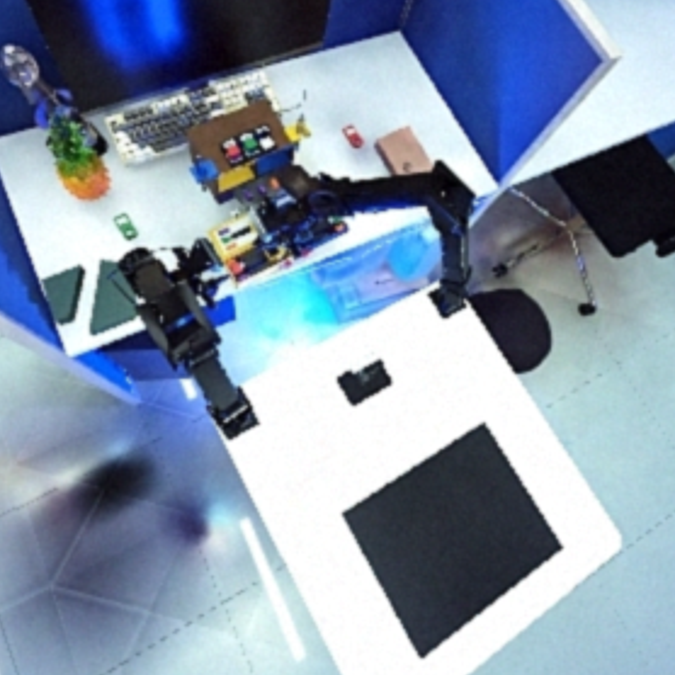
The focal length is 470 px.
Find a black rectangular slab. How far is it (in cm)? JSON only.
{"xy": [438, 528], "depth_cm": 103.8}
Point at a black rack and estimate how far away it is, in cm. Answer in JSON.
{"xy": [265, 129], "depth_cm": 113.0}
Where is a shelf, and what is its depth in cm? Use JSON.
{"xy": [197, 139], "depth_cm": 112.2}
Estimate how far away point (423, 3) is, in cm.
134.0
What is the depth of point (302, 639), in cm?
161.2
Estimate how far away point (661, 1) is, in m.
1.705
